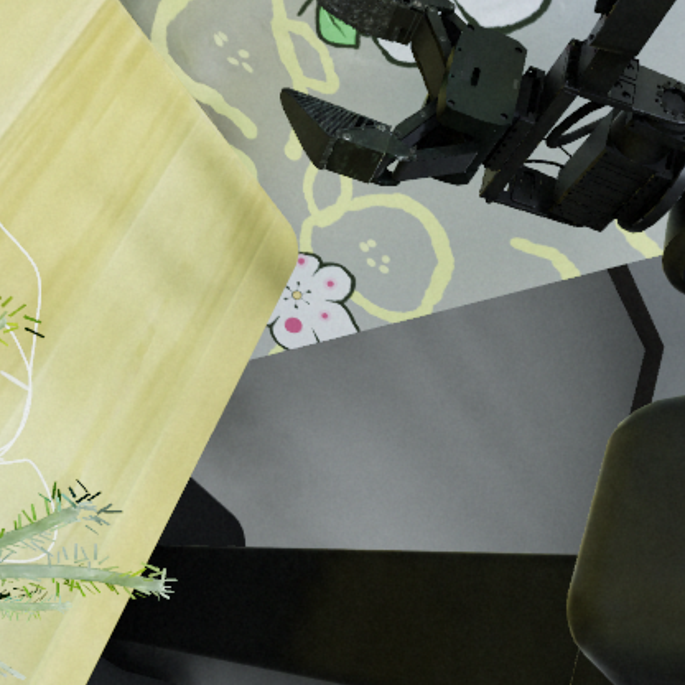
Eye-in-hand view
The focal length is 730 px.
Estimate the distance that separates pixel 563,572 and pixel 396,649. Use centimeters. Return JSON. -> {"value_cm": 15.5}
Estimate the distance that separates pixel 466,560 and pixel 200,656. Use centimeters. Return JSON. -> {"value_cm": 32.9}
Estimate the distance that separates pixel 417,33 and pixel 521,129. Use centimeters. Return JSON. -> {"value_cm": 11.2}
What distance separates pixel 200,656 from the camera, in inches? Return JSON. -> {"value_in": 30.7}
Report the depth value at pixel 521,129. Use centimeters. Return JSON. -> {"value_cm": 55.7}
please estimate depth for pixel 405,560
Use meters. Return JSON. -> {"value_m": 0.717}
